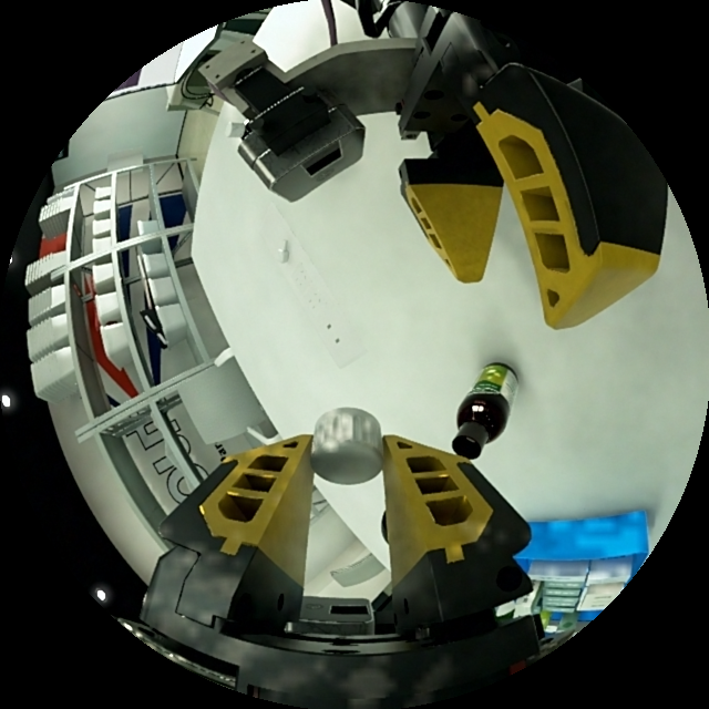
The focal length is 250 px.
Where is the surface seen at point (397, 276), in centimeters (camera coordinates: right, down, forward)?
(5.1, -9.3, 28.1)

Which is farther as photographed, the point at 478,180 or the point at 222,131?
the point at 222,131

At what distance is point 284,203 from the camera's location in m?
0.357

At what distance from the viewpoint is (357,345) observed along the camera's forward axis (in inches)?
14.68

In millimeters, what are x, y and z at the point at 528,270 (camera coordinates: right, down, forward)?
(161, -77, 178)

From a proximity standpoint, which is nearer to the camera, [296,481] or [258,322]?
[296,481]

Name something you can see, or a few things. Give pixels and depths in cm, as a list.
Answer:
- dark brown medicine bottle [486,417]: 17.1 cm
- white power strip [334,327]: 39.3 cm

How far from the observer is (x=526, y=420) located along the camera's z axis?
230 mm

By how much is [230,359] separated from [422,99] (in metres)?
1.601

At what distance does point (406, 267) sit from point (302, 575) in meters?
0.285

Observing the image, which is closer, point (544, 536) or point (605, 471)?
point (605, 471)

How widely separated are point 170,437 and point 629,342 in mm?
2018

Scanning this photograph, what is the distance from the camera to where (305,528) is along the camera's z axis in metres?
0.075

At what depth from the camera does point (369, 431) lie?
3.56 inches

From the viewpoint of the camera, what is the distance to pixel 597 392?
160mm

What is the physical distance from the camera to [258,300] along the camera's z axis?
1.781 feet

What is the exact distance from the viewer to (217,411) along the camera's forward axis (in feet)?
4.515

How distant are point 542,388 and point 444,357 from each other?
12.2 centimetres
